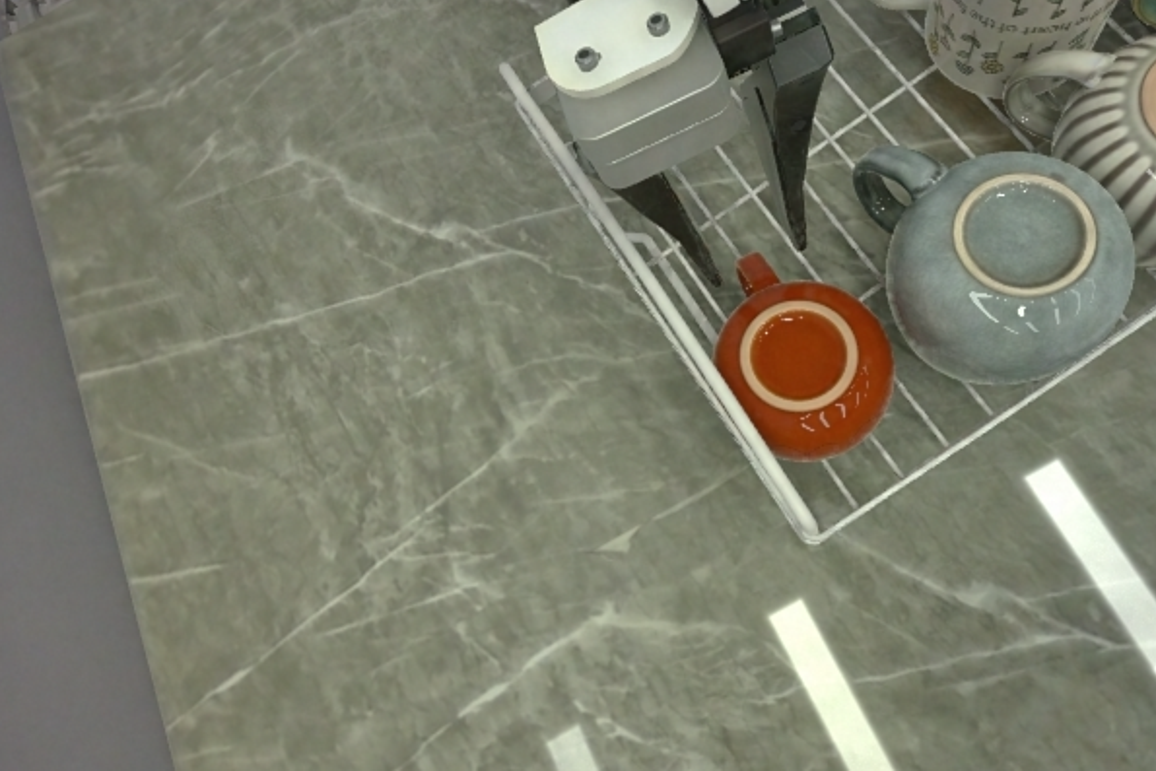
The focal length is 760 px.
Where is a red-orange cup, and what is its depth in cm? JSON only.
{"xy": [783, 336], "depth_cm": 33.6}
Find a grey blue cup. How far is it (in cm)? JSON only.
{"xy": [1044, 268], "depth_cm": 29.6}
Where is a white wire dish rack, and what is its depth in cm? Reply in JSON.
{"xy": [531, 109], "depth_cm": 34.3}
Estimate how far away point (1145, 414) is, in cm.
39.8
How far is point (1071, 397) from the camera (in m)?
0.407
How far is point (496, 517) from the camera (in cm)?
44.4
